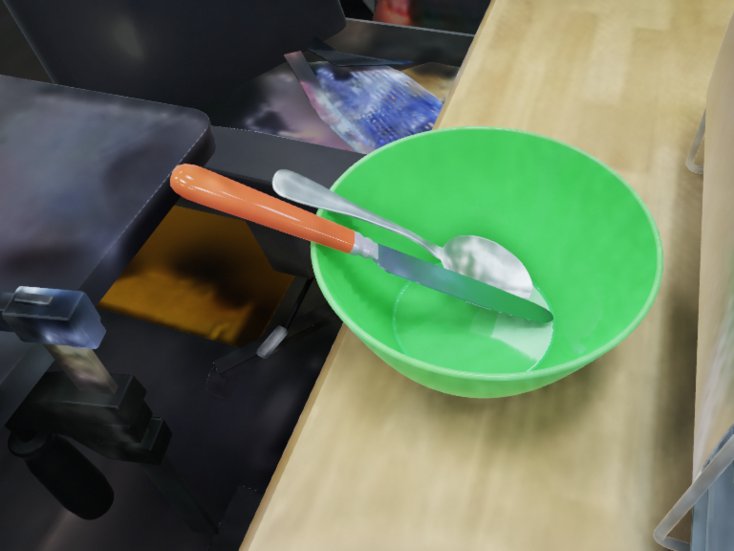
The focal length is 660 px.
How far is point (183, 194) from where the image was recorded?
0.904ft

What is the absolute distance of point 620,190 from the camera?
31.8 cm

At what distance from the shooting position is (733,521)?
25.5 cm

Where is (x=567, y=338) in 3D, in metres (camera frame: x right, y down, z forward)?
(0.101, 0.032, 0.331)

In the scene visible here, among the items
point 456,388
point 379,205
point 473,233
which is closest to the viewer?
point 456,388

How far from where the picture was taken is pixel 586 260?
0.339 meters

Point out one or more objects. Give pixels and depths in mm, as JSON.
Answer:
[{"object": "knife", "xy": [237, 197], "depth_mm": 282}, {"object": "silver spoon", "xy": [502, 269], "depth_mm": 365}]

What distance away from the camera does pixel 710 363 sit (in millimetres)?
244

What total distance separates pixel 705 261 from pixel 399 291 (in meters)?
0.153

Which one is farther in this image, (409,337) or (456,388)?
(409,337)

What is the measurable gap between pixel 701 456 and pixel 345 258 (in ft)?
0.587

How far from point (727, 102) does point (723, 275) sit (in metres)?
0.110

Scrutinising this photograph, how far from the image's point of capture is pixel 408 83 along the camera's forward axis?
2.589 feet

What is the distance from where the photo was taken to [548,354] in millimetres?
333

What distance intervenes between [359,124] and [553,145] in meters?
0.418

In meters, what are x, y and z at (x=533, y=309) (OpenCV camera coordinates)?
(0.087, 0.018, 0.344)

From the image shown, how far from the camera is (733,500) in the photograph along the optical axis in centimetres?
26.0

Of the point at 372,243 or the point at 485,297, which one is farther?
the point at 485,297
